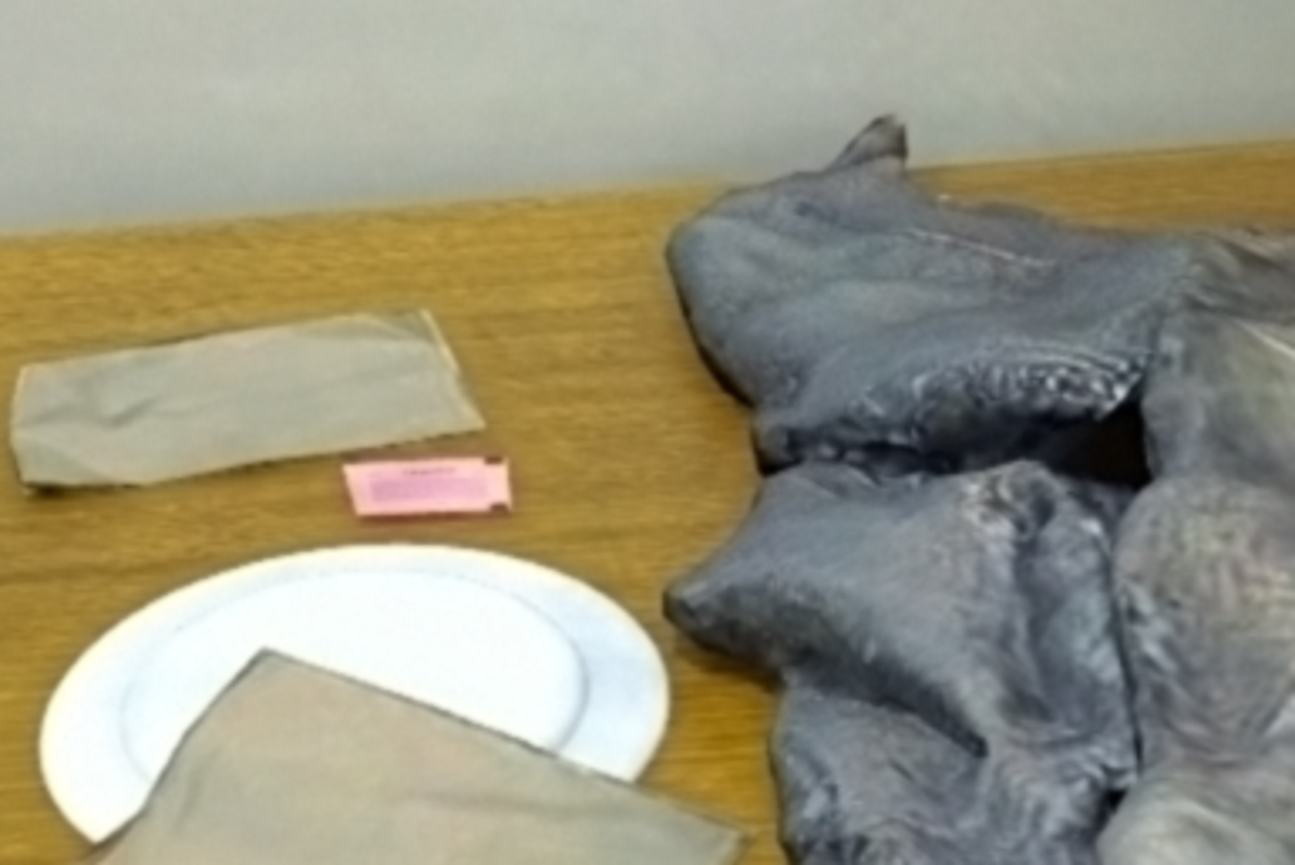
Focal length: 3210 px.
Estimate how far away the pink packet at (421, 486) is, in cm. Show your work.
Real span ~ 5.3 cm
Edge pixels: (350, 489), (507, 483)
Span in the image = sqrt((507 - 350)**2 + (489 - 483)**2) = 157 px
Distance = focal length * real span / span in the image = 3210 * 5.3 / 157 = 108.4 cm
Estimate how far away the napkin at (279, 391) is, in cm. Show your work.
Real span ~ 16.3 cm
Edge pixels: (10, 434), (457, 364)
Span in the image = sqrt((457 - 10)**2 + (434 - 364)**2) = 452 px
Distance = focal length * real span / span in the image = 3210 * 16.3 / 452 = 115.8 cm
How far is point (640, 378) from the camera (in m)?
1.152
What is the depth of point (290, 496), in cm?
109.1
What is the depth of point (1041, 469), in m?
0.938
